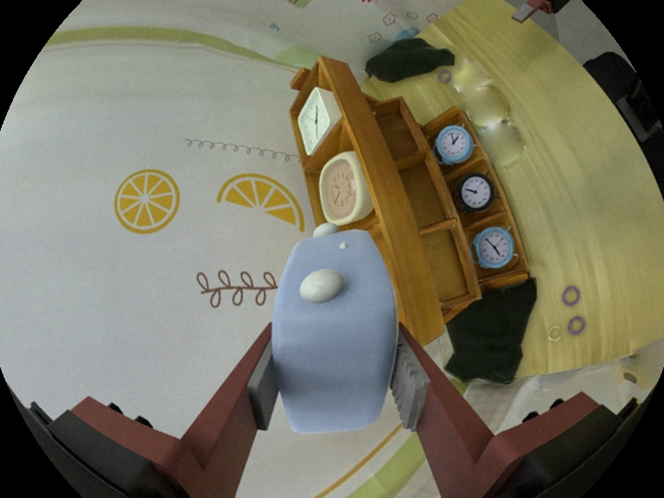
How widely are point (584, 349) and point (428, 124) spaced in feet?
2.15

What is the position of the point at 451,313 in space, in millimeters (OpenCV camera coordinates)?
(185, 100, 335)

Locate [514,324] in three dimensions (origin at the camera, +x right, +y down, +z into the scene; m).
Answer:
(0.388, 0.160, 0.396)

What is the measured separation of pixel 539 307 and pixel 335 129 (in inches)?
21.15

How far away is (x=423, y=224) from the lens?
403 mm

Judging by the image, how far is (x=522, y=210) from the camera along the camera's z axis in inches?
16.06

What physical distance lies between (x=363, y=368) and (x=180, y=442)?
5.4 centimetres

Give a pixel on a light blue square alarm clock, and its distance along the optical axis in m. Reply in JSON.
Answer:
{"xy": [321, 369], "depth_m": 0.067}

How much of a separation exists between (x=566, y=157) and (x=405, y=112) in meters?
0.36

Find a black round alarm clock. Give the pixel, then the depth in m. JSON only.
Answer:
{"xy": [478, 184], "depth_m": 0.451}

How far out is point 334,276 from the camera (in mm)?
70

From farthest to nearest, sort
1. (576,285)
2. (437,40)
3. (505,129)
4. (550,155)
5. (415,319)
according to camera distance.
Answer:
1. (437,40)
2. (505,129)
3. (550,155)
4. (576,285)
5. (415,319)

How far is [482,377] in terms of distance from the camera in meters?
0.45

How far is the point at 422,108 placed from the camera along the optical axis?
565 millimetres

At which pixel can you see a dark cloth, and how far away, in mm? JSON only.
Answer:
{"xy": [402, 51], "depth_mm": 499}

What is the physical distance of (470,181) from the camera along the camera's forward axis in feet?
1.52

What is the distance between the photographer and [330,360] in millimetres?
66

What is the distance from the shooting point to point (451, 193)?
21.01 inches

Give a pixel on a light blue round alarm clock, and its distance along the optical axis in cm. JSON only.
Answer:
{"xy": [498, 242], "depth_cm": 42.9}

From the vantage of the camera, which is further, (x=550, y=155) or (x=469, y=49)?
(x=469, y=49)

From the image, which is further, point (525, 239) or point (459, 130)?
point (459, 130)
